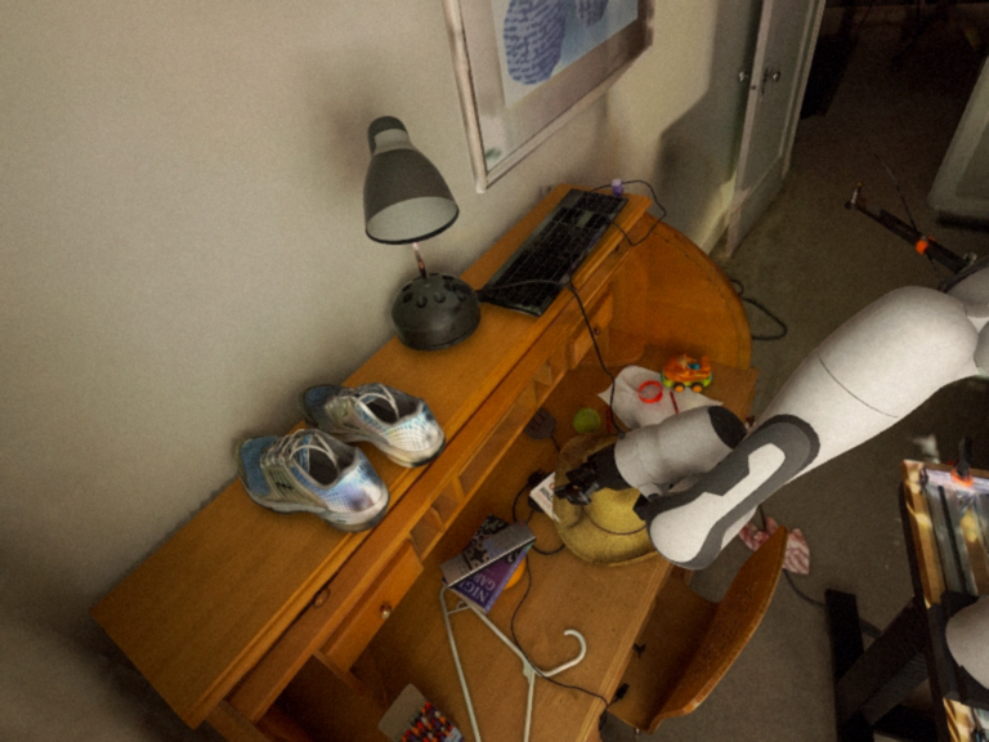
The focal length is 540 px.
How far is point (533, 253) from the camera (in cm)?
112.1
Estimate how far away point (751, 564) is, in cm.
113.1
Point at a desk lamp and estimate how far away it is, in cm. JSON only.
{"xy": [420, 195], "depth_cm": 62.3}
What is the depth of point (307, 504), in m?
0.742
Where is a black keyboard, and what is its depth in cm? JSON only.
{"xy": [531, 262], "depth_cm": 110.1}
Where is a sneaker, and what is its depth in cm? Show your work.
Position in the image: (303, 481)
Edge pixels: (302, 512), (324, 432)
Size in pixels = √((324 − 302)² + (512 − 432)²) = 83 px
True size ≈ 11.9 cm
Depth = focal length × true size ÷ size in pixels = 540 × 11.9 ÷ 83 = 77.4 cm
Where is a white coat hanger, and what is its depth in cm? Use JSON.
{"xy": [529, 673], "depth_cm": 95.9}
